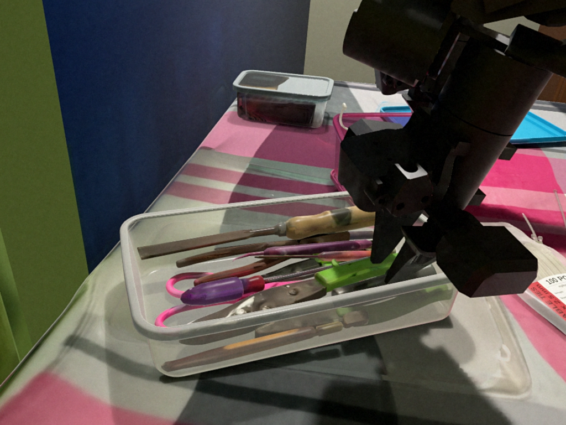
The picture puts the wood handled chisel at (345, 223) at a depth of 19.1 inches.
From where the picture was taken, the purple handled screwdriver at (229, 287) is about 16.1 inches away.
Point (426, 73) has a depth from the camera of 12.4 inches.
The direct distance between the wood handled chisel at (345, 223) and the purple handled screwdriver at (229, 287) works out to 5.5 inches.
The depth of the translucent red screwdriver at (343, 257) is 18.3 inches.
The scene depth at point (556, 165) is 29.5 inches.
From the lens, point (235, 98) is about 41.4 inches away.
